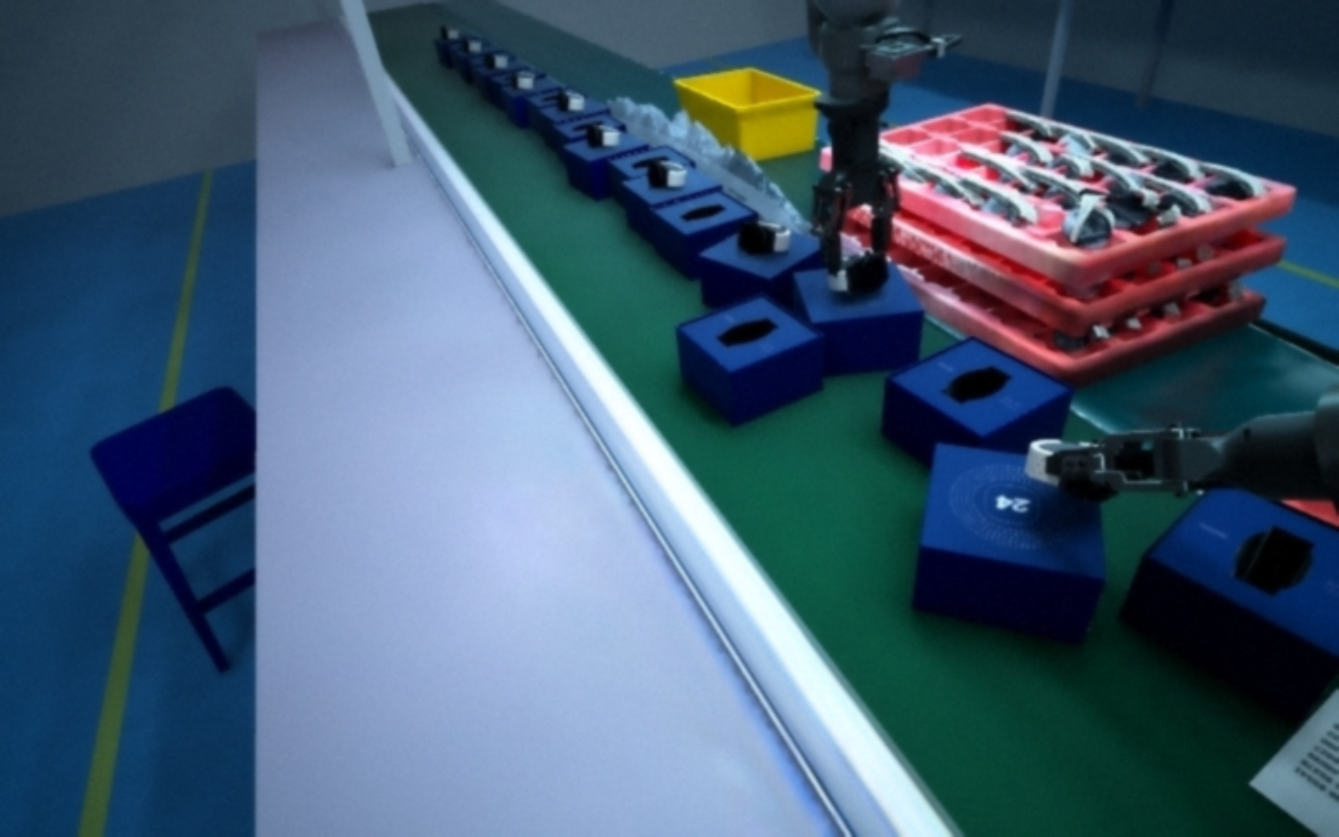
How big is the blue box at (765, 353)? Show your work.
True span ≈ 16.5 cm
Opposite edges: (687, 383), (820, 333)
Span in the image = √((820 − 687)² + (383 − 333)²) = 142 px
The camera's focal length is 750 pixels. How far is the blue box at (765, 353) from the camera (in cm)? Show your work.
Depth = focal length × true span / span in the image = 750 × 16.5 / 142 = 87.1 cm
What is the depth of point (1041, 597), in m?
0.554
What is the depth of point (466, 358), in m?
1.003
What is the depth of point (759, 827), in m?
0.491
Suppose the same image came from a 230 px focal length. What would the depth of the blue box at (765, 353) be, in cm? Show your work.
Depth = focal length × true span / span in the image = 230 × 16.5 / 142 = 26.7 cm
